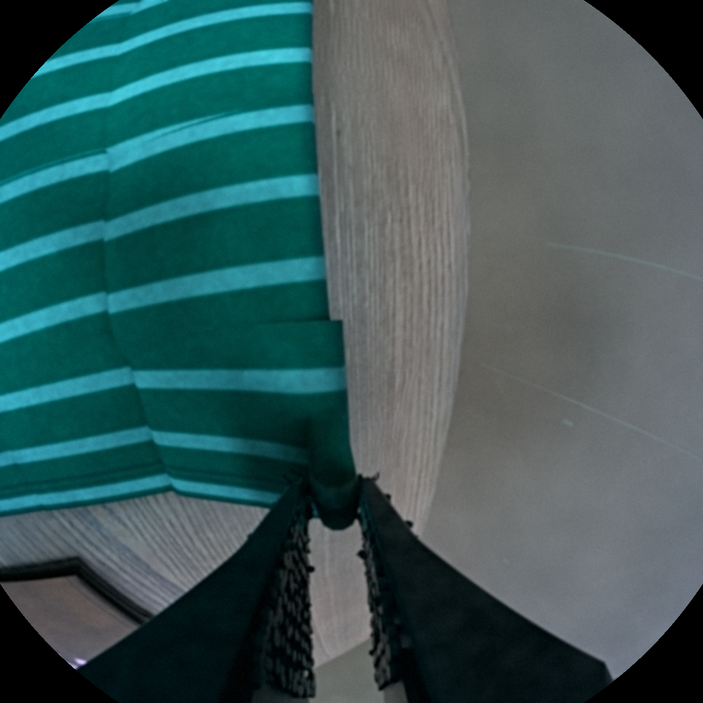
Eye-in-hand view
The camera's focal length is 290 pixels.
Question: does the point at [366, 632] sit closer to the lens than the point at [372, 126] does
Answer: No.

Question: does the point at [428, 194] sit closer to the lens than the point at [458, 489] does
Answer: Yes.

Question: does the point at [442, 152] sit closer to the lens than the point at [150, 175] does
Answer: No.

